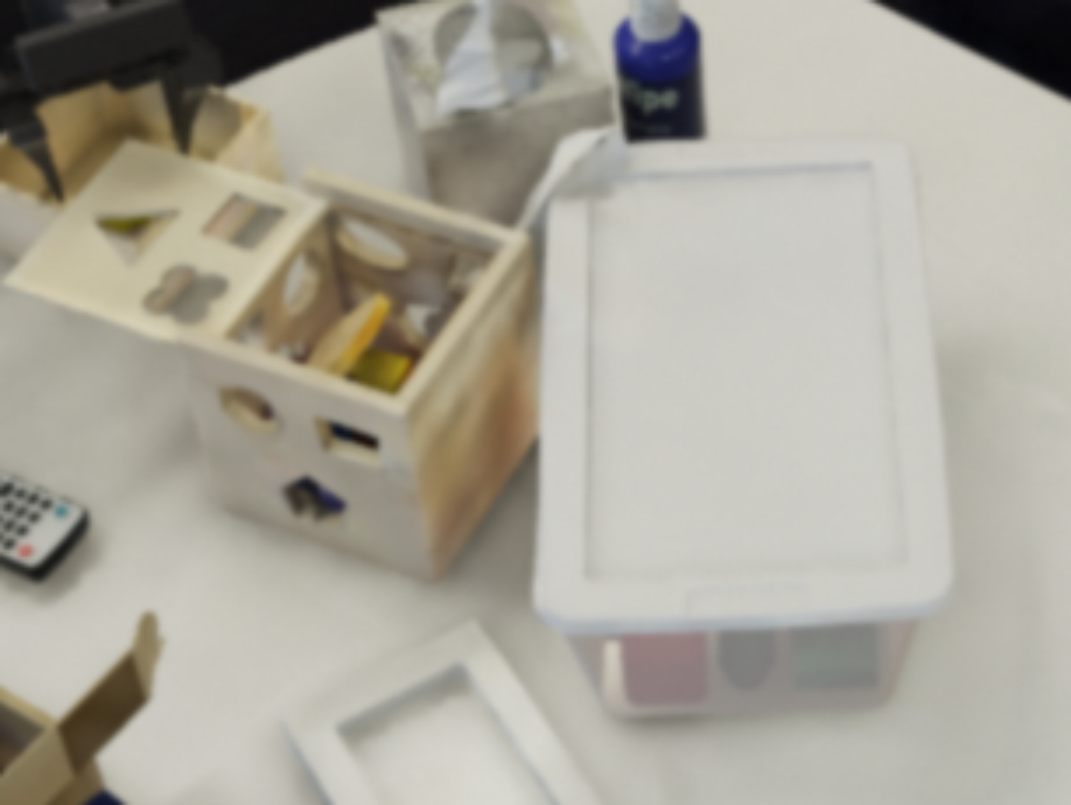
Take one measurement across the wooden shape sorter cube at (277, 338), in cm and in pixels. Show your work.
Actual span ≈ 19.2 cm
Edges: (220, 503), (334, 175)
Span in pixels = √((334 - 220)² + (503 - 175)²) = 347 px
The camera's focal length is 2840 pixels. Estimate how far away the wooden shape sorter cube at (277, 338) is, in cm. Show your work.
Distance from the camera = focal length · actual span / span in pixels = 2840 · 19.2 / 347 = 157.1 cm
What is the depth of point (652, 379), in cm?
148.2
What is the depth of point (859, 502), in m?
1.42
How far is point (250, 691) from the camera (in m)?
1.50
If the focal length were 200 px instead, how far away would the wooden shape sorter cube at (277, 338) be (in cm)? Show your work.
Distance from the camera = focal length · actual span / span in pixels = 200 · 19.2 / 347 = 11.1 cm
